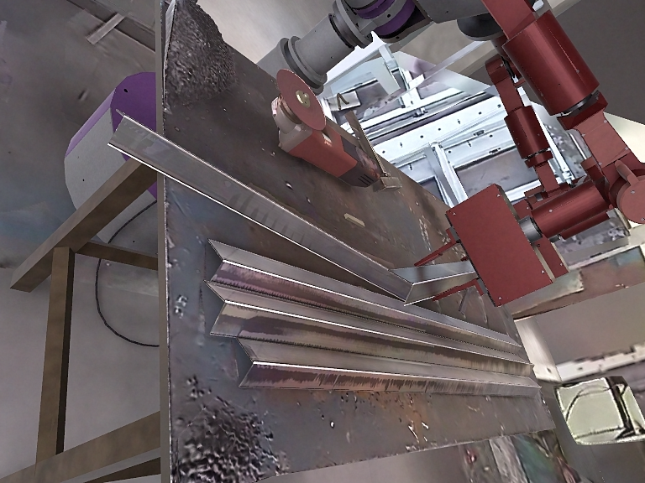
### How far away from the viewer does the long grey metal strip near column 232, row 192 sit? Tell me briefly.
Close to 54.4 centimeters.

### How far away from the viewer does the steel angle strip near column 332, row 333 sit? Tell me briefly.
Close to 56.1 centimeters.

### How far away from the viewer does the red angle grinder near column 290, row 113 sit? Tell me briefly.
Close to 66.9 centimeters.

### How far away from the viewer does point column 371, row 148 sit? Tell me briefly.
Close to 99.3 centimeters.

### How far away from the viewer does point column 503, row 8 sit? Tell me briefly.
Close to 51.0 centimeters.

